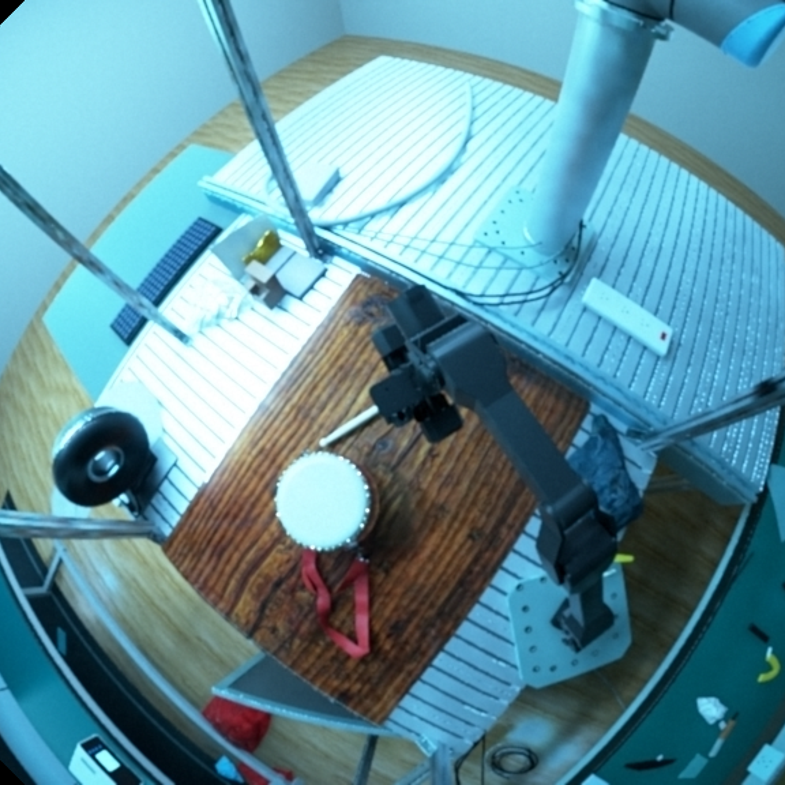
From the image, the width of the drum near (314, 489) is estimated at 17.2cm.
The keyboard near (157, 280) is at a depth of 90.5cm.
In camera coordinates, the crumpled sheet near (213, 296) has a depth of 82.7cm.
